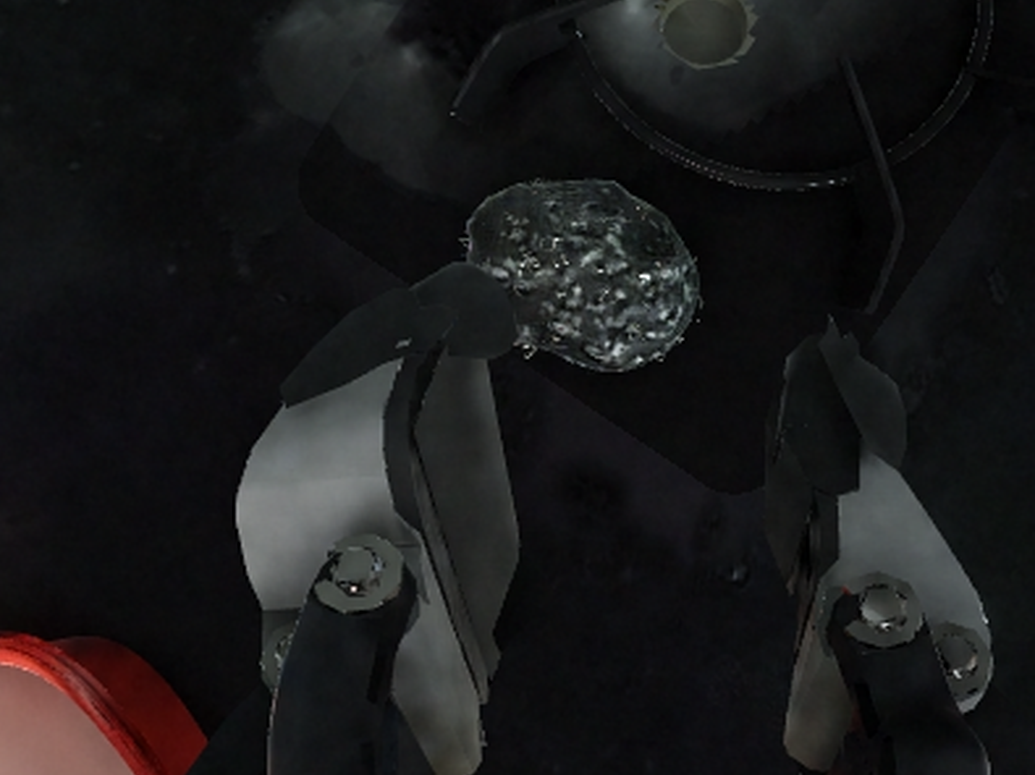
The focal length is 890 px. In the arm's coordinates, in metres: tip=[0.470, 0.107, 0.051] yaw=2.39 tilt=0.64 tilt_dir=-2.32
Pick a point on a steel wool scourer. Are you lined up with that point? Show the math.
Steel wool scourer: pixel (627, 284)
Where the gripper would land, going straight down: (648, 323)
Error right in the image ≈ -0.005 m
Error up in the image ≈ 0.010 m
Image right, in the arm's axes = (cos(yaw), sin(yaw)) = (cos(2.39), sin(2.39)) = (-0.731, 0.683)
Image up, in the arm's axes = (-sin(yaw), cos(yaw)) = (-0.683, -0.731)
Move = error right × image right + error up × image up = -0.005 × (-0.731, 0.683) + 0.010 × (-0.683, -0.731) = (-0.003, -0.011) m
Target = tip + move = (0.470, 0.107) + (-0.003, -0.011) = (0.467, 0.096) m
Distance to move = √((-0.003)² + (-0.011)²) = 0.011 m
Lined up (within 0.02 m)? 0.011 < 0.02, so yes
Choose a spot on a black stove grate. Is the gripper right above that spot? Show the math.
Black stove grate: pixel (499, 56)
Where the gripper would land, going straight down: (648, 323)
Error right in the image ≈ -0.040 m
Error up in the image ≈ 0.075 m
Image right, in the arm's axes = (cos(yaw), sin(yaw)) = (cos(2.39), sin(2.39)) = (-0.731, 0.683)
Image up, in the arm's axes = (-sin(yaw), cos(yaw)) = (-0.683, -0.731)
Move = error right × image right + error up × image up = -0.040 × (-0.731, 0.683) + 0.075 × (-0.683, -0.731) = (-0.022, -0.082) m
Target = tip + move = (0.470, 0.107) + (-0.022, -0.082) = (0.448, 0.025) m
Distance to move = √((-0.022)² + (-0.082)²) = 0.085 m
Lined up (within 0.02 m)? 0.085 ≥ 0.02, so no
